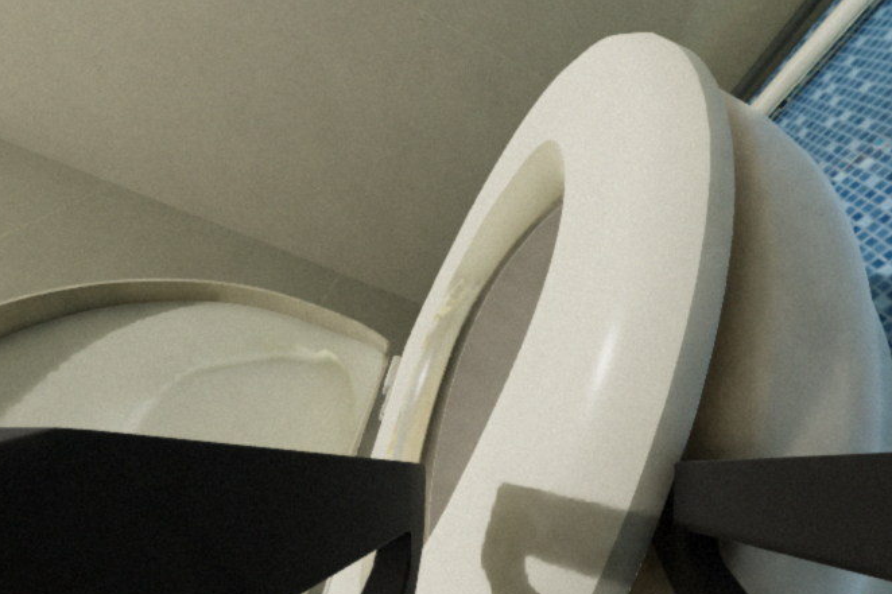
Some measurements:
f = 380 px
Sideways and up-down adjustment to point the claw at point column 437, row 294? Answer in cm.
=> 6 centimetres to the left / 6 centimetres up.
How much more must the gripper move forward for its fingers to be level with point column 431, row 468? Answer in cm.
=> Approximately 28 centimetres.
How much does the wrist need to advance for the fingertips to be even with point column 437, row 294? Answer in cm.
=> Approximately 30 centimetres.
Along the gripper frame's vertical axis, how far is point column 787, row 167 from where the gripper points? Answer in cm.
=> 8 centimetres up.
If the gripper were to line up with point column 787, row 167, would it shift left or right?
=> Right.
